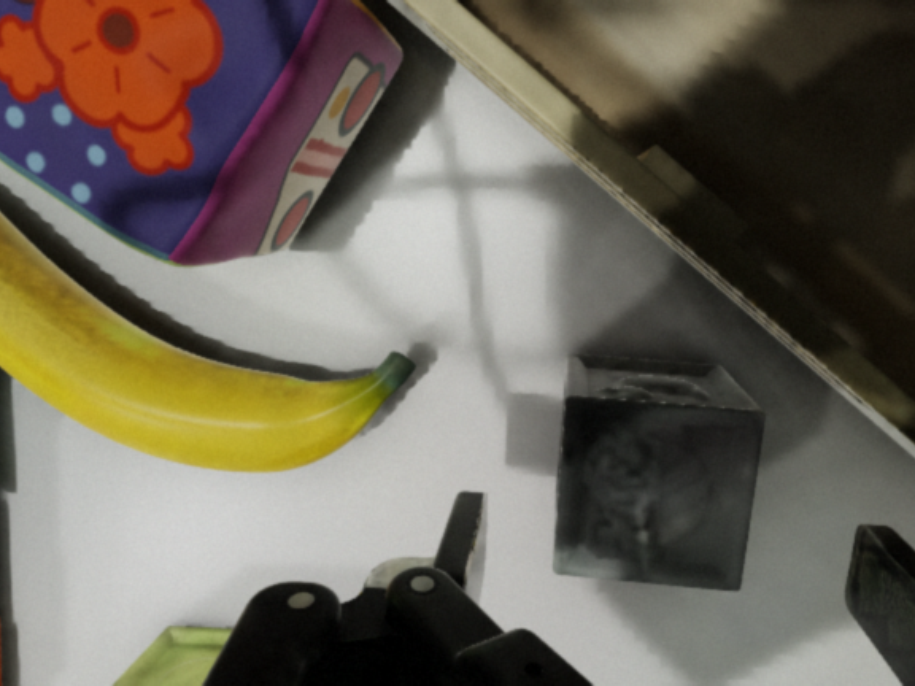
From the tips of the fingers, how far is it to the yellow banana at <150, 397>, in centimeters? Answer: 15.8cm
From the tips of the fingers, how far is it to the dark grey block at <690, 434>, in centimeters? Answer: 2.6cm
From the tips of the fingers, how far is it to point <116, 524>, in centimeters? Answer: 21.5cm
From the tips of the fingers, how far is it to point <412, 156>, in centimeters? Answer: 13.9cm
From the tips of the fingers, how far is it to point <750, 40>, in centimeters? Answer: 14.5cm
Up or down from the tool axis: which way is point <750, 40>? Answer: up
